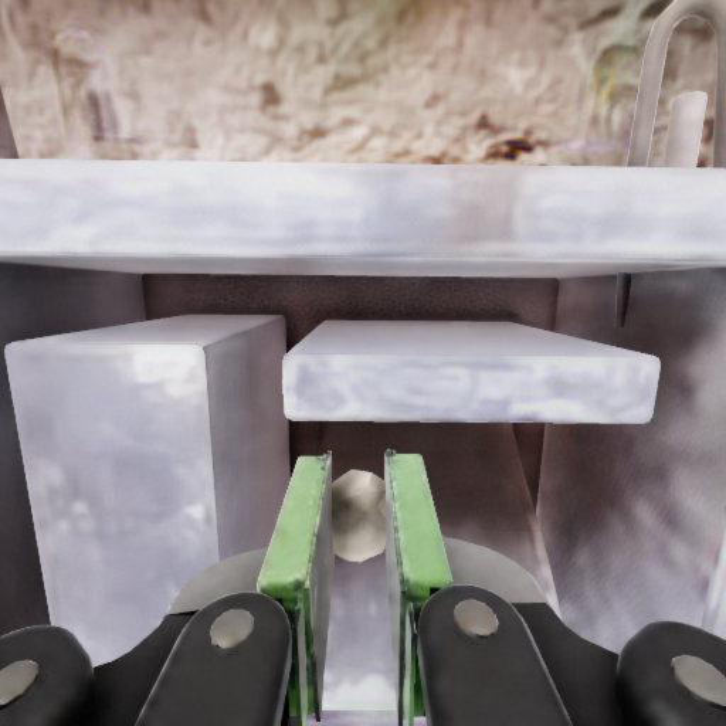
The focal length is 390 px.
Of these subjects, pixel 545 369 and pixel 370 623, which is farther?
pixel 370 623

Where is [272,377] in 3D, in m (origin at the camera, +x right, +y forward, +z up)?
(-0.038, 0.162, -0.006)

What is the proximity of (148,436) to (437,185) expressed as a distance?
0.091 meters

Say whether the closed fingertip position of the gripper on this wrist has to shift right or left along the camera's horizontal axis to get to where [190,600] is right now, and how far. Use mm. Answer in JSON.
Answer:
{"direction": "left", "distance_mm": 22}

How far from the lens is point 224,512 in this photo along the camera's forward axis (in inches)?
4.17

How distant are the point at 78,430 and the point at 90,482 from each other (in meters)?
0.014

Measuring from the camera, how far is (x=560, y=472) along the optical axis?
18.2cm

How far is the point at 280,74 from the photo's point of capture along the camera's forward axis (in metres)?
0.189

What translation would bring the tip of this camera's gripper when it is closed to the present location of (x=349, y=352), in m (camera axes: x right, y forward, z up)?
(-0.002, 0.008, 0.033)

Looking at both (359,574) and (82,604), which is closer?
(82,604)

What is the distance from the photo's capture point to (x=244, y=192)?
8.6 cm

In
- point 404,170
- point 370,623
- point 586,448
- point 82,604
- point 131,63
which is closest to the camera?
point 404,170

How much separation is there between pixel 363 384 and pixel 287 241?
0.124 feet

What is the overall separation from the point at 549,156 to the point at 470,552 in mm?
203

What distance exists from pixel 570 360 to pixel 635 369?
0.053ft

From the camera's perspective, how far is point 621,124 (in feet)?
0.625

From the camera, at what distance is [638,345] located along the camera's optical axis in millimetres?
132

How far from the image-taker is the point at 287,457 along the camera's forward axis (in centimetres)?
19.4

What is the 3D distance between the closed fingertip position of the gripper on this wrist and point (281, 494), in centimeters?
10.6

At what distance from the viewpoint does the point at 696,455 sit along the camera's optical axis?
10.9cm

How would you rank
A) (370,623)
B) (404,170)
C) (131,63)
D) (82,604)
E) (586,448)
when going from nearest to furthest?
(404,170) → (82,604) → (370,623) → (586,448) → (131,63)

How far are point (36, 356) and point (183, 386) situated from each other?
35 mm

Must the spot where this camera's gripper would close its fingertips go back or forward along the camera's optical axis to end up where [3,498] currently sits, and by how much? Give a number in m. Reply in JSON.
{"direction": "forward", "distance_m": 0.027}

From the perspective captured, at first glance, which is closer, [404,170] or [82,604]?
[404,170]

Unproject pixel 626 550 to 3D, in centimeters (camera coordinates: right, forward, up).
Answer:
(9.4, 13.8, -6.7)

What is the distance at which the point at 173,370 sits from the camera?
3.65 inches

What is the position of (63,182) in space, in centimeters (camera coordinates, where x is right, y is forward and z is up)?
(-6.6, 8.6, 4.0)
